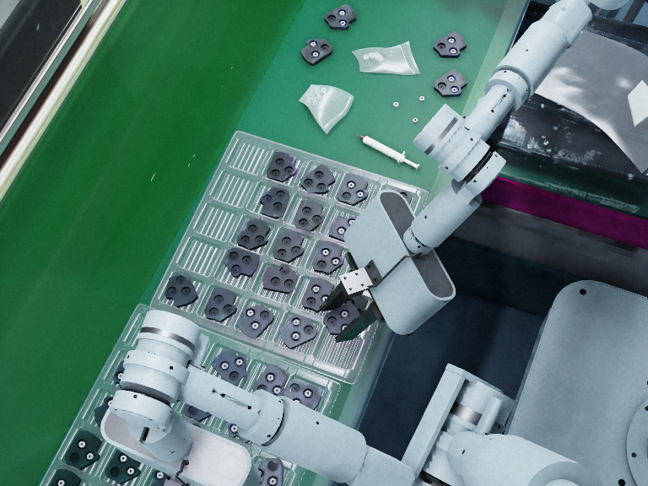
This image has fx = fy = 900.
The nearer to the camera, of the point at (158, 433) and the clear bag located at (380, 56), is the point at (158, 433).
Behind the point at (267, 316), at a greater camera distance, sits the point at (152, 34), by 0.22 m.
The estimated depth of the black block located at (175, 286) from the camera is 1.26 m.
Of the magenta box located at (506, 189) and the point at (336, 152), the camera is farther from the magenta box located at (506, 189).
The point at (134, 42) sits 1.45 m from the camera.
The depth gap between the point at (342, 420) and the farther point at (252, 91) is 0.22 m.
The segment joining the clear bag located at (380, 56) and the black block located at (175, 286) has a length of 0.48 m.
